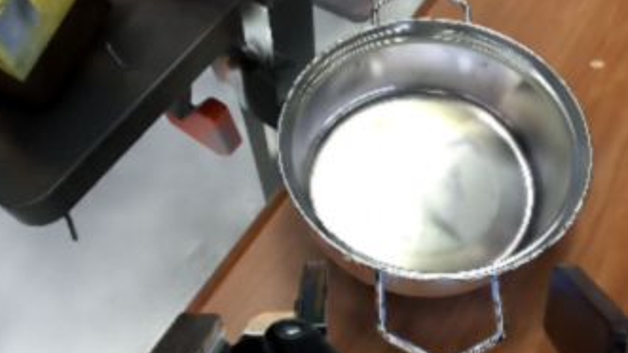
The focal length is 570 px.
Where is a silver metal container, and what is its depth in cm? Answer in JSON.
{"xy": [389, 105], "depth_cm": 22.6}
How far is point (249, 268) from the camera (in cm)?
20.1
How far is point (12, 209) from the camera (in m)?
0.270
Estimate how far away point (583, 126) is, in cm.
18.2
